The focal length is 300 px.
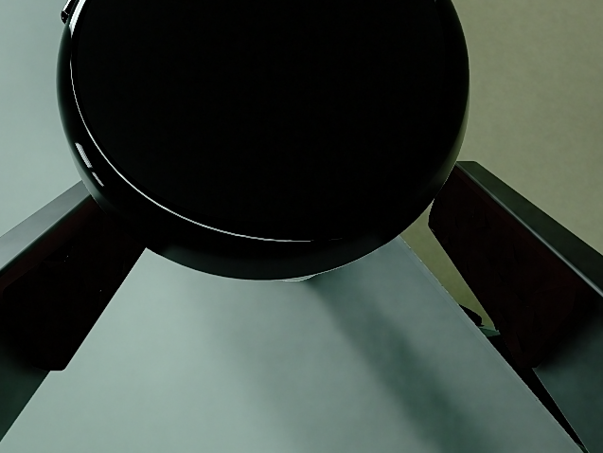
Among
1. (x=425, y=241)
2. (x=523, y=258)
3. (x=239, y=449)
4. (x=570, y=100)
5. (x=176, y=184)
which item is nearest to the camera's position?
(x=176, y=184)

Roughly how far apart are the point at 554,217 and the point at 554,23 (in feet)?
2.289

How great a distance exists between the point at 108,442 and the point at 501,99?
4.079 ft

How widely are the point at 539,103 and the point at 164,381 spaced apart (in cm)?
129.0

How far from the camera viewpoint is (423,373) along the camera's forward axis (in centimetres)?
12.4

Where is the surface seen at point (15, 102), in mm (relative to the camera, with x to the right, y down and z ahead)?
(-137, -59, 145)

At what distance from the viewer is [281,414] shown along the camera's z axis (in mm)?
121

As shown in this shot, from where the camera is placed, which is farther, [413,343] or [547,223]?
[413,343]

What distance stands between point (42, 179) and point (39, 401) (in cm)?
9.3

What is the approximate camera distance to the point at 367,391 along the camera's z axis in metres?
0.122

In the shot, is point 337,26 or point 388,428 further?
point 388,428

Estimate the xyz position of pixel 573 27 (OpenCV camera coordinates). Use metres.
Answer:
(0.940, -0.689, 1.048)

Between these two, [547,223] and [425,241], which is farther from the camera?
[425,241]

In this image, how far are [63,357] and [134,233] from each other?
3.3 cm

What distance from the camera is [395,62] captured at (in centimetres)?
2.7

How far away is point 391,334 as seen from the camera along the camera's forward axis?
127mm

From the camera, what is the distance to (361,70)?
0.087ft

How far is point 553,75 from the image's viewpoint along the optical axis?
3.318 ft

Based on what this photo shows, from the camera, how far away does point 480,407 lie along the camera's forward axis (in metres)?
0.122

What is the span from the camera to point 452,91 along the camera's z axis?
0.087 ft

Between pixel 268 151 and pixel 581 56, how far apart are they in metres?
1.494

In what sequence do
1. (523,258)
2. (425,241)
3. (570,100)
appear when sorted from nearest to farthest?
1. (523,258)
2. (425,241)
3. (570,100)

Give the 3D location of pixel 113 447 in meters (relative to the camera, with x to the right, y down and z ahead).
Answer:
(-0.073, 0.086, 0.118)
